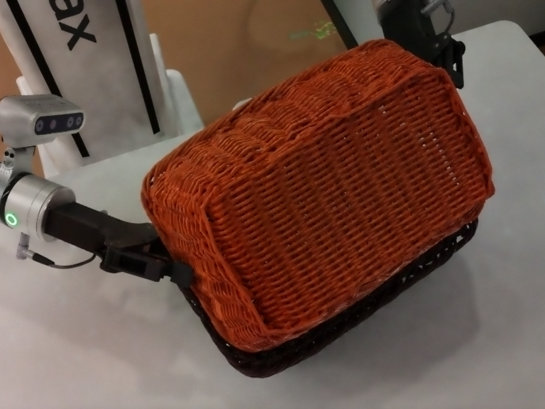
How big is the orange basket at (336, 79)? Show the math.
Real span ≈ 26.4 cm
Opposite edges: (193, 268), (463, 103)
Apparent span = √((463 - 193)² + (268 - 103)²) = 316 px
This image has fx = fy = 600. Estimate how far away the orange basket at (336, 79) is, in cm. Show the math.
Depth = focal length · real span / apparent span = 600 · 26.4 / 316 = 50.1 cm
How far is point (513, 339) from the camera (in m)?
0.63
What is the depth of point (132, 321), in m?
0.68
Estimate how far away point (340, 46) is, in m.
1.83
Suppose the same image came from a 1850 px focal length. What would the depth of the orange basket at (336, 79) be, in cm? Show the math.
Depth = focal length · real span / apparent span = 1850 · 26.4 / 316 = 154.6 cm
